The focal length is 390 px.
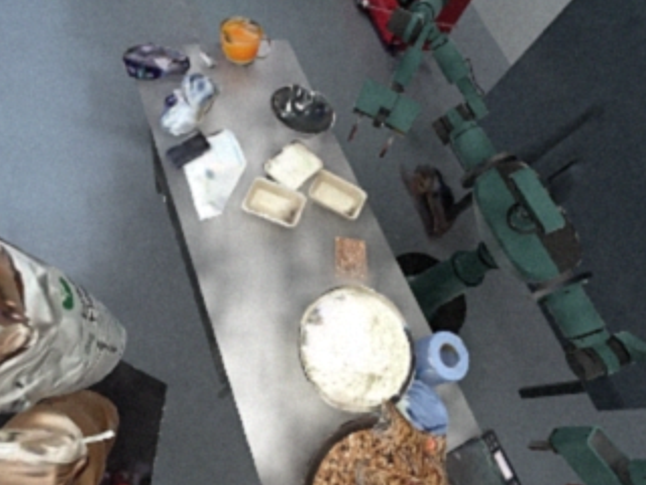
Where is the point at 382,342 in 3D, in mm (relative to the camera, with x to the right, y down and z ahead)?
(144, 251, 999)

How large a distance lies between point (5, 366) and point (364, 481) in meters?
0.707

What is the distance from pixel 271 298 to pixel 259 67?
91.4cm

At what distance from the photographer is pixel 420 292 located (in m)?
1.791

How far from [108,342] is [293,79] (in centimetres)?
113.1

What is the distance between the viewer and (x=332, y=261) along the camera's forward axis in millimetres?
1228

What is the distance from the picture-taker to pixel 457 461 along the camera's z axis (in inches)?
40.82

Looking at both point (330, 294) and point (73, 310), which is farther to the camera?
point (330, 294)

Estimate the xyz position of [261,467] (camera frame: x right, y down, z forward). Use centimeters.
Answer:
(-15.3, 53.9, 92.3)

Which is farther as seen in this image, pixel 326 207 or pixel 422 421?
pixel 326 207

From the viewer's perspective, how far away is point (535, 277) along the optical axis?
41.10 inches

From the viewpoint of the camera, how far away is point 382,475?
0.794 m

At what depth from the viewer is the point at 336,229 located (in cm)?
128.5

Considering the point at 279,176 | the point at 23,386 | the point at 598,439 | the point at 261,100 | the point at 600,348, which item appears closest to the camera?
the point at 598,439

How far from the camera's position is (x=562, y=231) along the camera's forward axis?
3.409 feet

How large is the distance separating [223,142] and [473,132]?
786 mm

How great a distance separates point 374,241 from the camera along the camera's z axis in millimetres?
1313
